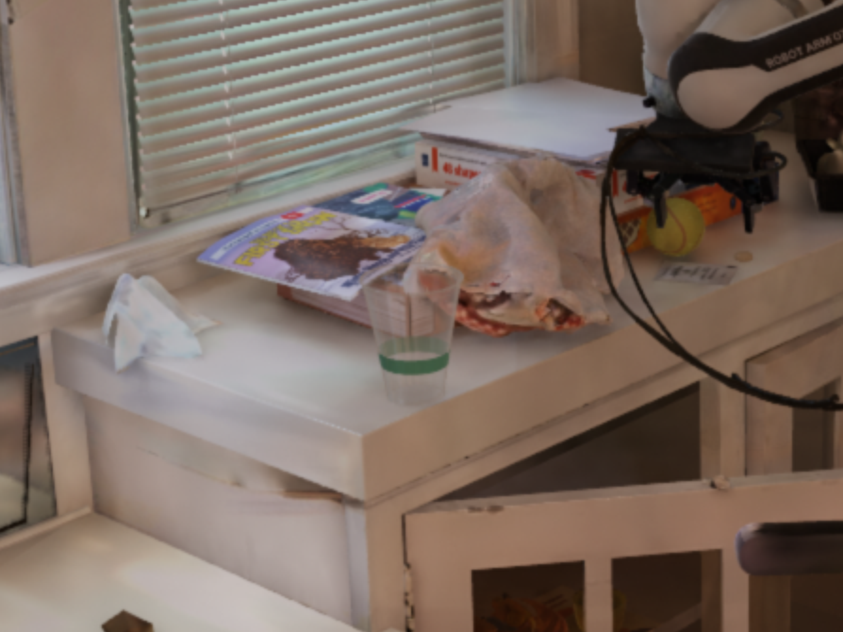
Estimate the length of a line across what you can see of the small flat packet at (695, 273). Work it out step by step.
Physical span ≈ 8.0 cm
Edges: (658, 270), (733, 276)
Apparent span = √((733 - 658)² + (276 - 270)²) = 75 px
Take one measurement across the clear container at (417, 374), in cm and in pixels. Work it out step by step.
Physical span ≈ 13.2 cm
Edges: (411, 262), (411, 405)
Apparent span = 405 - 262 = 143 px
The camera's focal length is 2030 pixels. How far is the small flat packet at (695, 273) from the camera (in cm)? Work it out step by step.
Distance = focal length · physical span / apparent span = 2030 · 8.0 / 75 = 216.5 cm
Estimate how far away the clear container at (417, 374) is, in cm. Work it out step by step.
Distance = focal length · physical span / apparent span = 2030 · 13.2 / 143 = 187.4 cm
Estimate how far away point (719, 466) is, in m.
2.19
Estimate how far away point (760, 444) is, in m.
2.21
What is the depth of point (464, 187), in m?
2.01
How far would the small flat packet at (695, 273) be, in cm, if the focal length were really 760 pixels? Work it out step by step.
Distance = focal length · physical span / apparent span = 760 · 8.0 / 75 = 81.1 cm
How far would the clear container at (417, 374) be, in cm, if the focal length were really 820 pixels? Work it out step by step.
Distance = focal length · physical span / apparent span = 820 · 13.2 / 143 = 75.7 cm
